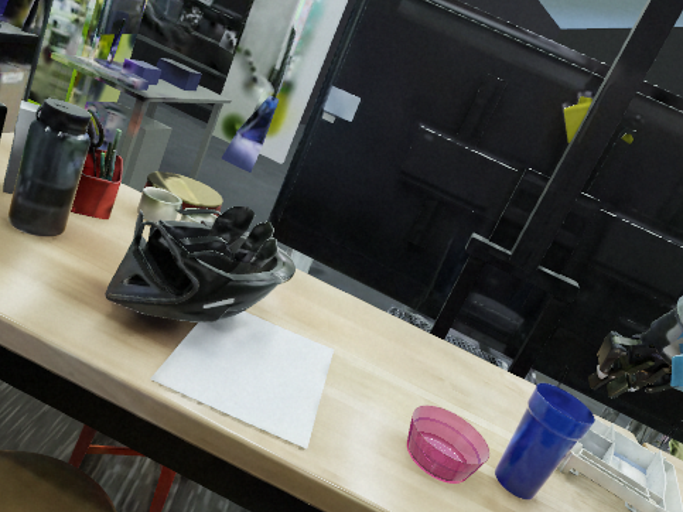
* **the blue cup located at [555, 416] z distance from camera (centimetres):** 78.0
* **3D dist the blue cup located at [555, 416] to the pink bowl located at [458, 443] (centimetres):** 15.5
* **depth to the black bike helmet located at [209, 259] (centimetres):** 96.6
